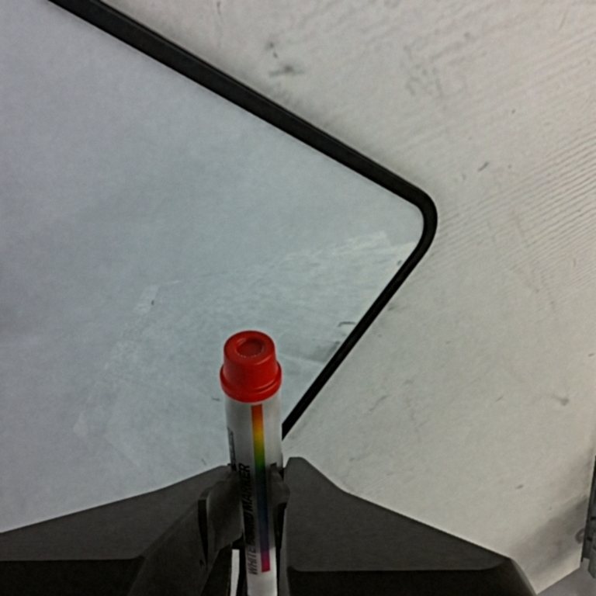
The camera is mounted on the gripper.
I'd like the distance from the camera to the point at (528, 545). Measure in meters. approximately 0.536 m
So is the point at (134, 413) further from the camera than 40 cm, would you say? no
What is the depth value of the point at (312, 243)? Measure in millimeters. approximately 233 mm
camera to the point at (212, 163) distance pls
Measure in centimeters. approximately 19.6 cm
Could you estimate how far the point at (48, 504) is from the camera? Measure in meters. approximately 0.255 m
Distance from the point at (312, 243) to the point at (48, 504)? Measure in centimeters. approximately 14.8 cm
